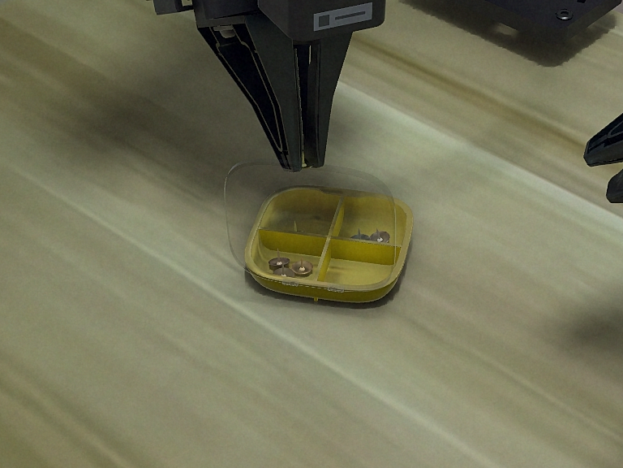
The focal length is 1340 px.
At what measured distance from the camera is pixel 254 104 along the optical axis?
2.054 feet

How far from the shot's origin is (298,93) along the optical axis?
59.4 centimetres

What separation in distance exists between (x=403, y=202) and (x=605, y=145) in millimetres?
164

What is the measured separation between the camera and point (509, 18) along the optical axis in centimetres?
75.2

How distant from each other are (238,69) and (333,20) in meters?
0.111

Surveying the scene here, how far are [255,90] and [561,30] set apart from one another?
20.5 cm

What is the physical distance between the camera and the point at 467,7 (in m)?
0.771

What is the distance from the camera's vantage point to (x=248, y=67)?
2.038ft

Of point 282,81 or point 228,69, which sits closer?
point 282,81

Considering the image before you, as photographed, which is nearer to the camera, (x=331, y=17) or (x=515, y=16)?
(x=331, y=17)

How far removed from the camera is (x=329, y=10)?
0.514 metres

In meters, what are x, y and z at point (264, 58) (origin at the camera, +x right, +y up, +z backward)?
(-0.020, 0.075, -0.577)

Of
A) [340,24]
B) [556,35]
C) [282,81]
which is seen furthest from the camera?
[556,35]

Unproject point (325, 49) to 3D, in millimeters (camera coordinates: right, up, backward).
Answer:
(6, 81, -589)

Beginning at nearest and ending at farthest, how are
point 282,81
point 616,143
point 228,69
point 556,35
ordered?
point 616,143 → point 282,81 → point 228,69 → point 556,35

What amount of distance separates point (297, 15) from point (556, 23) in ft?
0.881

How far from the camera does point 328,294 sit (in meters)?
0.611

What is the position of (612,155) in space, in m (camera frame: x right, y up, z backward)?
(0.110, 0.029, -0.490)

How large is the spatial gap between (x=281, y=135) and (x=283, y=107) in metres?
0.019

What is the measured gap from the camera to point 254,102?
0.626m

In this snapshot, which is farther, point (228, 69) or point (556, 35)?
point (556, 35)

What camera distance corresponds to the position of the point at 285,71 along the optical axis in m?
0.585

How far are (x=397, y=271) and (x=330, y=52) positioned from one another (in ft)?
0.342
